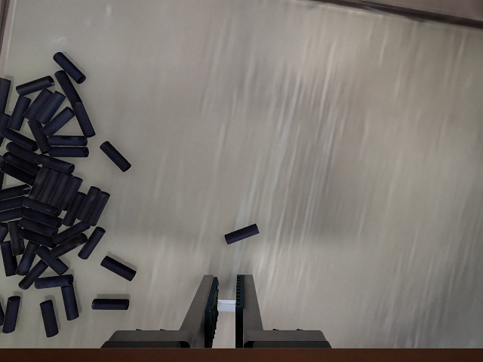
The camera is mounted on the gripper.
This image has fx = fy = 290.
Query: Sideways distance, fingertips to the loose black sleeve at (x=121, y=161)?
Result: left 6.3 cm
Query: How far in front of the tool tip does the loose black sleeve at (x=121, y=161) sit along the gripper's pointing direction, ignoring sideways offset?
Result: 0.7 cm
